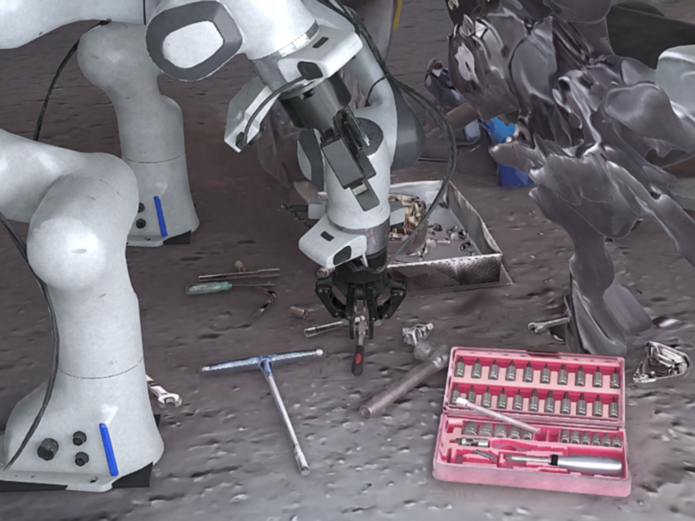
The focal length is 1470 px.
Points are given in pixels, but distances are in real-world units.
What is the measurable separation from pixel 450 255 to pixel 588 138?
539 mm

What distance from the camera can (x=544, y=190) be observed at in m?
2.089

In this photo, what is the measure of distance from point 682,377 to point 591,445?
0.250m

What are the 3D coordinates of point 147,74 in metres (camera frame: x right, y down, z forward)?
(-0.333, -0.309, 2.448)

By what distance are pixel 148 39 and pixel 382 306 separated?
0.668 meters

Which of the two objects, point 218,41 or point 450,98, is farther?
point 450,98

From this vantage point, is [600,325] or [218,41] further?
[600,325]

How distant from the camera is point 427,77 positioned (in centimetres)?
296.8

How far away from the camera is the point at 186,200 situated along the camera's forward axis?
259.3 cm

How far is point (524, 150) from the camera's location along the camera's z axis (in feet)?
6.773

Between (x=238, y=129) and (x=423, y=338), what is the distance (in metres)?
0.676

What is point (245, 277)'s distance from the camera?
242.4 centimetres

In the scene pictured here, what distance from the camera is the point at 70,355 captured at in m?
1.821

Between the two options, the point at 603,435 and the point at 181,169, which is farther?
the point at 181,169

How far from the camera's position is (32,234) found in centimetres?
169.1

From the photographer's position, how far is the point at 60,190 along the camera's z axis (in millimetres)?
1739

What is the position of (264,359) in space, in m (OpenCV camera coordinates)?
(-0.120, 0.143, 2.127)
